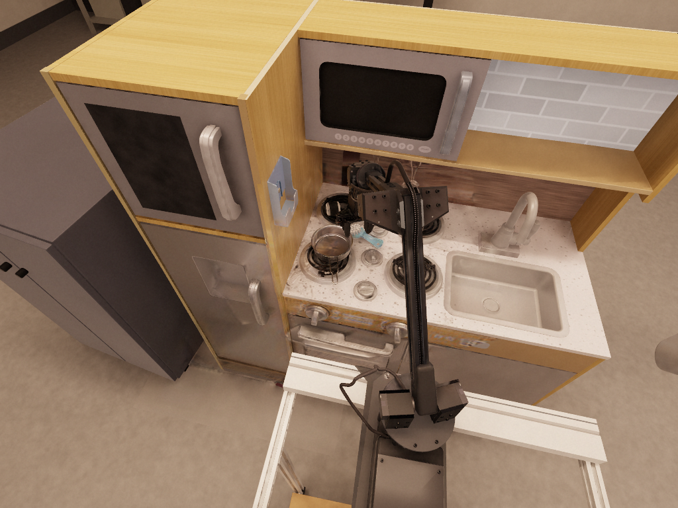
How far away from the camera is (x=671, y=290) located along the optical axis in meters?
1.571

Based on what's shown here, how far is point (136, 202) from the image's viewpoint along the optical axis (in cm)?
66.2

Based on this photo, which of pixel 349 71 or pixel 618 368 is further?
pixel 618 368

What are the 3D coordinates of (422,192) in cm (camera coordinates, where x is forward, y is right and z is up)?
(42.8, 9.9, 7.3)

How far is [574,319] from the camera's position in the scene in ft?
2.548

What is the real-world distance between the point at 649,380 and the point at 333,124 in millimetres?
1485

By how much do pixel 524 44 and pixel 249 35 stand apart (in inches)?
17.07

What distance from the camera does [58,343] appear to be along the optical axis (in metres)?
1.361

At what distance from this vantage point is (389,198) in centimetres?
42.4

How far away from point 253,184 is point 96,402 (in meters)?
1.144

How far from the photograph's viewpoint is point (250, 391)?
4.158 ft

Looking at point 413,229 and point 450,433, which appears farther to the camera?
point 450,433

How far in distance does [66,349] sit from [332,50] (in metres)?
1.433

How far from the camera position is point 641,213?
186.7 centimetres

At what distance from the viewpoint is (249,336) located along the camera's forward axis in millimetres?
1033

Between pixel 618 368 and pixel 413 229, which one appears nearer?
pixel 413 229

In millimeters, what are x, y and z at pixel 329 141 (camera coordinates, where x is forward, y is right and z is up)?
(741, -20, 232)
